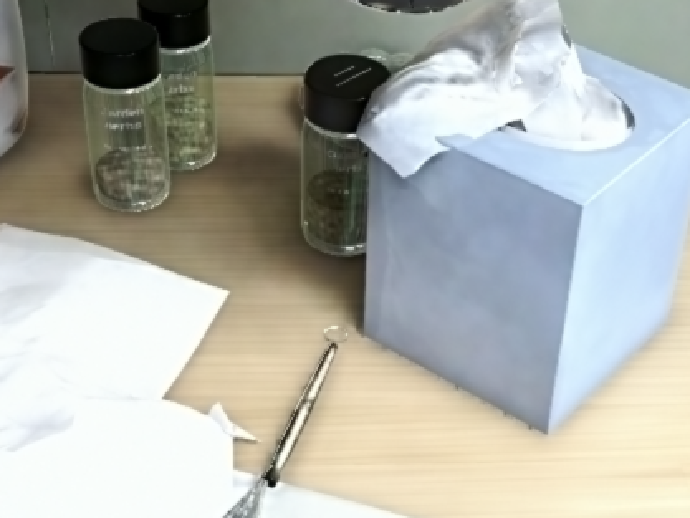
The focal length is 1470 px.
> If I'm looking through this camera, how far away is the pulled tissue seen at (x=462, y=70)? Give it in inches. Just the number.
26.5
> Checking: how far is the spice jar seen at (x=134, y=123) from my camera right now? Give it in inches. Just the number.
30.5
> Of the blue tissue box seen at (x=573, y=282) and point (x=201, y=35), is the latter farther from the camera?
yes
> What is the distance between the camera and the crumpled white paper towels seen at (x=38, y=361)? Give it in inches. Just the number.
25.3
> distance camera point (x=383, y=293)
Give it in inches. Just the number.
27.7
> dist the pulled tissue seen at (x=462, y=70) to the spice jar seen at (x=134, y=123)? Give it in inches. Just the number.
7.6
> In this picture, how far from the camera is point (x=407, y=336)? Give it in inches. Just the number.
27.9
